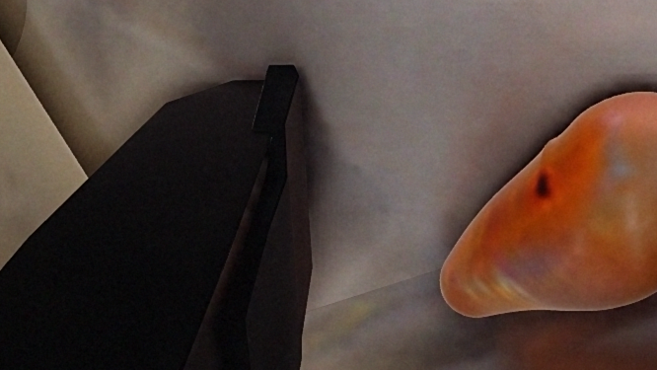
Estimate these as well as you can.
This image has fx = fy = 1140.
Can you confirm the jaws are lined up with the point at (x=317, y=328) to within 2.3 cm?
No

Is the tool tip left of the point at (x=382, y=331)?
No

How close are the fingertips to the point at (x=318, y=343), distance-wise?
3.6 cm

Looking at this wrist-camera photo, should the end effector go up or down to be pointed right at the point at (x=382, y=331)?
Down

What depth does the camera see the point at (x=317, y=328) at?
13.8 cm

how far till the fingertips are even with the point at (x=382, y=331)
0.6 cm

